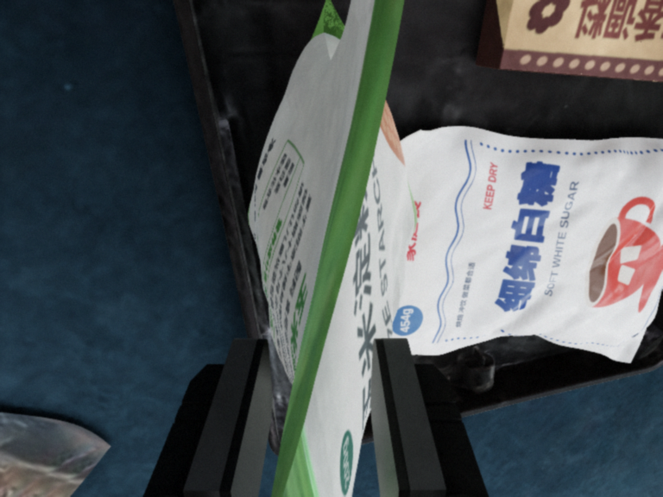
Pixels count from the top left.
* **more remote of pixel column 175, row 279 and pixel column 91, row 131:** Pixel column 175, row 279.
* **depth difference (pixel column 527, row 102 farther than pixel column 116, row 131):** 36 mm.
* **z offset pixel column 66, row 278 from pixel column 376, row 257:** 104 mm.
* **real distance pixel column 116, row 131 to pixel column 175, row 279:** 81 mm.
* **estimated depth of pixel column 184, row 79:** 211 mm.
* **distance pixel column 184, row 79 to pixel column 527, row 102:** 176 mm.
